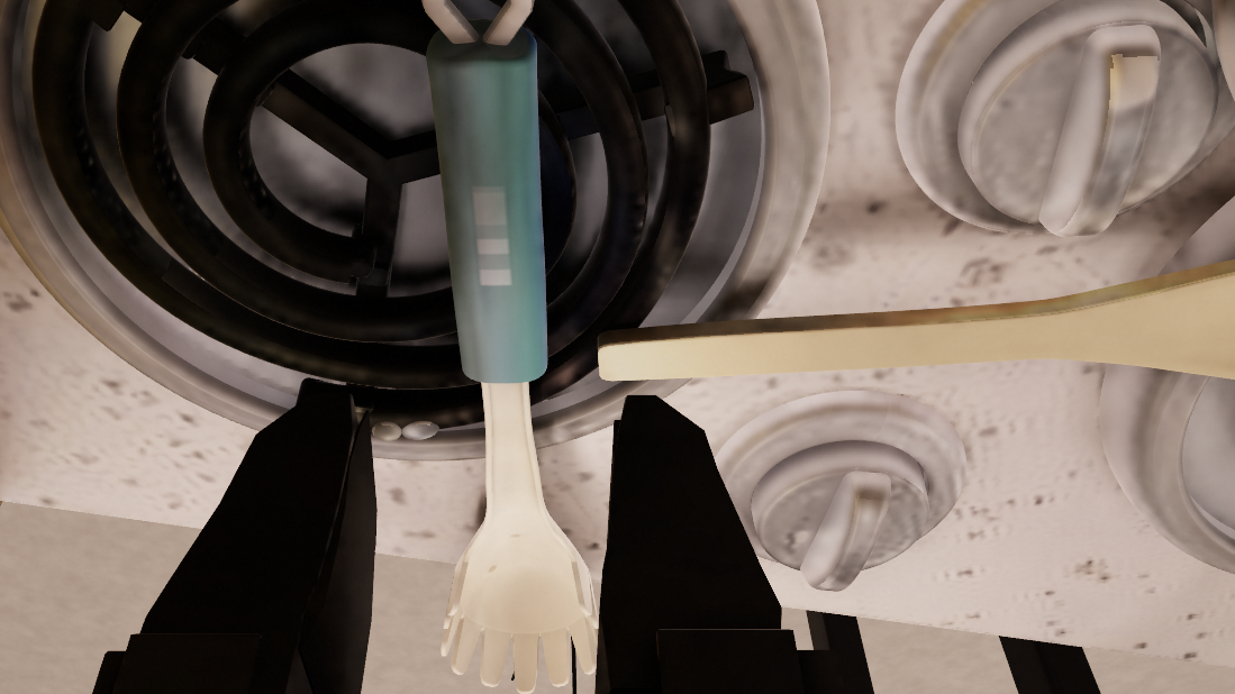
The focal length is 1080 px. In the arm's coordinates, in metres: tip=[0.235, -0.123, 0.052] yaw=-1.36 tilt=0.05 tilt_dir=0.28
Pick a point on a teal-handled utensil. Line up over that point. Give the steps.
Teal-handled utensil: at (492, 225)
Spot straight below the gripper: (497, 305)
Error right in the image ≈ 0.000 m
Error up in the image ≈ 0.015 m
Image right, in the arm's axes = (cos(yaw), sin(yaw)) = (cos(-1.36), sin(-1.36)) = (0.209, -0.978)
Image up, in the arm's axes = (-sin(yaw), cos(yaw)) = (0.978, 0.209)
Move = error right × image right + error up × image up = 0.000 × (0.209, -0.978) + 0.015 × (0.978, 0.209) = (0.015, 0.003) m
New position = tip + move = (0.235, -0.123) + (0.015, 0.003) = (0.250, -0.120) m
Distance to move = √(0.015² + 0.003²) = 0.015 m
Lined up before the move (within 0.02 m)? 0.015 < 0.02, so yes
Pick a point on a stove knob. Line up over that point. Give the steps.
Stove knob: at (1098, 63)
Spot straight below the gripper: (497, 305)
Error right in the image ≈ 0.083 m
Error up in the image ≈ 0.030 m
Image right, in the arm's axes = (cos(yaw), sin(yaw)) = (cos(-1.36), sin(-1.36)) = (0.209, -0.978)
Image up, in the arm's axes = (-sin(yaw), cos(yaw)) = (0.978, 0.209)
Move = error right × image right + error up × image up = 0.083 × (0.209, -0.978) + 0.030 × (0.978, 0.209) = (0.047, -0.075) m
New position = tip + move = (0.235, -0.123) + (0.047, -0.075) = (0.282, -0.198) m
Distance to move = √(0.047² + (-0.075)²) = 0.089 m
Lined up before the move (within 0.02 m)? 0.089 ≥ 0.02, so no
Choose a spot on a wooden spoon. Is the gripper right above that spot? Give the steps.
Wooden spoon: at (1128, 325)
Spot straight below the gripper: (497, 305)
Error right in the image ≈ 0.099 m
Error up in the image ≈ -0.010 m
Image right, in the arm's axes = (cos(yaw), sin(yaw)) = (cos(-1.36), sin(-1.36)) = (0.209, -0.978)
Image up, in the arm's axes = (-sin(yaw), cos(yaw)) = (0.978, 0.209)
Move = error right × image right + error up × image up = 0.099 × (0.209, -0.978) + (-0.010) × (0.978, 0.209) = (0.011, -0.099) m
New position = tip + move = (0.235, -0.123) + (0.011, -0.099) = (0.246, -0.222) m
Distance to move = √(0.011² + (-0.099)²) = 0.100 m
Lined up (within 0.02 m)? 0.100 ≥ 0.02, so no
